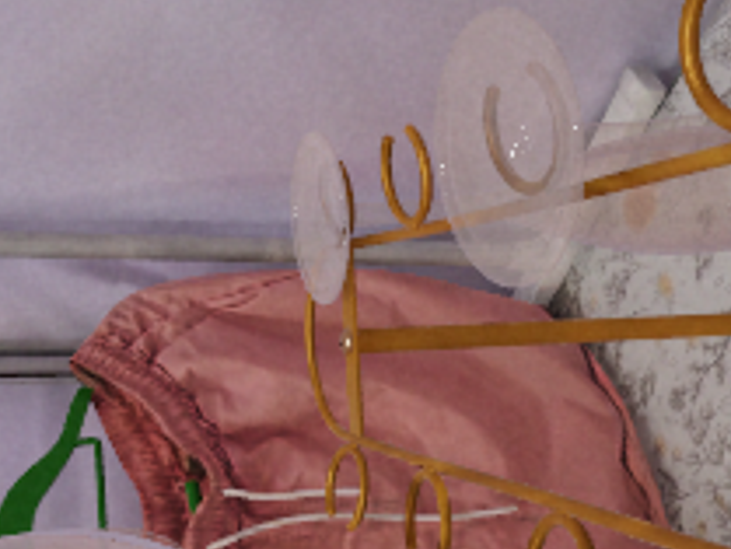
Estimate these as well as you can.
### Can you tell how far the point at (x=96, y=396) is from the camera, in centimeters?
70 centimeters

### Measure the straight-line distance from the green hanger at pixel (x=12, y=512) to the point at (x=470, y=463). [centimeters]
30 centimeters

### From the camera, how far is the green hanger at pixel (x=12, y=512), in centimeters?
61 centimeters

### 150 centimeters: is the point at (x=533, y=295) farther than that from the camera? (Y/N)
N

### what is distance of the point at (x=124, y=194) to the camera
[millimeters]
776 millimeters

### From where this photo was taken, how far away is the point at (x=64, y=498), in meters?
0.83 meters

